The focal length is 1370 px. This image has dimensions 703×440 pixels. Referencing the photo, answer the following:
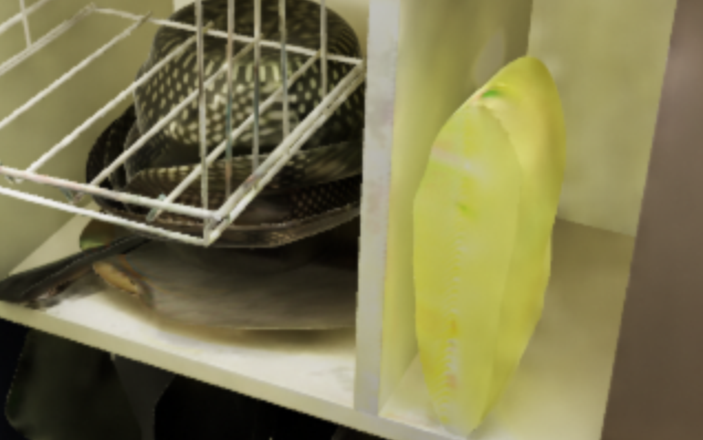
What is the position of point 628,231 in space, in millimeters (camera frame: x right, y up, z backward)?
(234, -9, -1158)

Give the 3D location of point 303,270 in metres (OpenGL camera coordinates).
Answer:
(-0.037, -0.040, -1.067)

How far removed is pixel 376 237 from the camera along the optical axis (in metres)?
0.878

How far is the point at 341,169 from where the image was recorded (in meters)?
1.007

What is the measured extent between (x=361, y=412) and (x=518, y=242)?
0.635 feet

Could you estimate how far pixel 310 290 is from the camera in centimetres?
104.2

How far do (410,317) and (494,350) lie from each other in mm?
99

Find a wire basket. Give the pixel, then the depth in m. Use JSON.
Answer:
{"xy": [14, 180], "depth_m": 0.810}

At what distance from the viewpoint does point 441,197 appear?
84.5 cm

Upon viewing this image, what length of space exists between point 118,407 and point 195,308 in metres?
0.307

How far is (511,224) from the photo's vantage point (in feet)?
2.737

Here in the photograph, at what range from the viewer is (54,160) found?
3.628ft

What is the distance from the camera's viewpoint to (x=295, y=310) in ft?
3.333

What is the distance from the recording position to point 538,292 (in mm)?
903
